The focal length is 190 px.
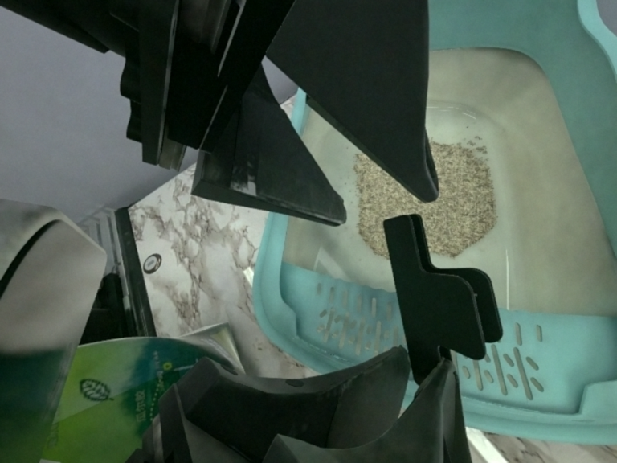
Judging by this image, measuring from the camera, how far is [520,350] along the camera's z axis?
0.475ft

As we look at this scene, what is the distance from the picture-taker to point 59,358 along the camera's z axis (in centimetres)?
2.8

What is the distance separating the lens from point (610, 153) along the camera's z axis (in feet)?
0.55

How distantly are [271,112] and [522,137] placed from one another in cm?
36.3

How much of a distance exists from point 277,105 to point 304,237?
0.23m

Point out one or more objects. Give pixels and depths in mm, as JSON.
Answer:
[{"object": "black bag clip", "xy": [435, 306], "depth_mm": 98}]

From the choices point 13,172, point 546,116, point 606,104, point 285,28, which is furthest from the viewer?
point 13,172

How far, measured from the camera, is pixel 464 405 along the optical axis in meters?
0.14

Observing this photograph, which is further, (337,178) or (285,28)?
(337,178)

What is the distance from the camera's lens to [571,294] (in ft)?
0.60

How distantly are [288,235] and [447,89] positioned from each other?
1.249ft

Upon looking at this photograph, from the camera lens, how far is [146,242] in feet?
1.34

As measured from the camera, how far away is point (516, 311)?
0.16 meters

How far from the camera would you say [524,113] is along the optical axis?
0.888 ft

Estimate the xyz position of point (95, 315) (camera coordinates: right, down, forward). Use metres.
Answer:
(-0.343, 0.135, 0.313)

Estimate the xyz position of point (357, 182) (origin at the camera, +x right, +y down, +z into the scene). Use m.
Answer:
(0.088, -0.088, 0.346)

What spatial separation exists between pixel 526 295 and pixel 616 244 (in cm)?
9.1

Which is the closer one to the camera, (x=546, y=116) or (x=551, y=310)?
(x=551, y=310)
